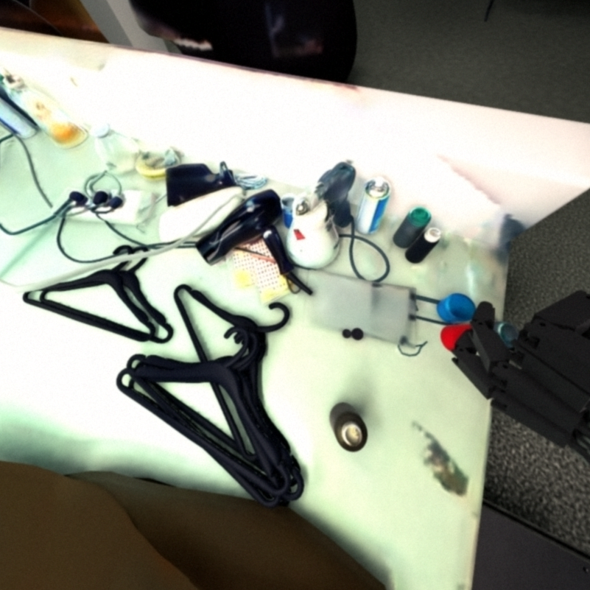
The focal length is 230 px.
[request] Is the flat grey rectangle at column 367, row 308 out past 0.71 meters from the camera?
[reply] no
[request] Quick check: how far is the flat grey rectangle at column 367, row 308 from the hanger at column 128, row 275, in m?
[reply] 0.552
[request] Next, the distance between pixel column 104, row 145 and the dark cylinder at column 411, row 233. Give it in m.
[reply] 0.822
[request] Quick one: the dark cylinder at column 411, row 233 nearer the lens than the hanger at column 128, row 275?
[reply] yes
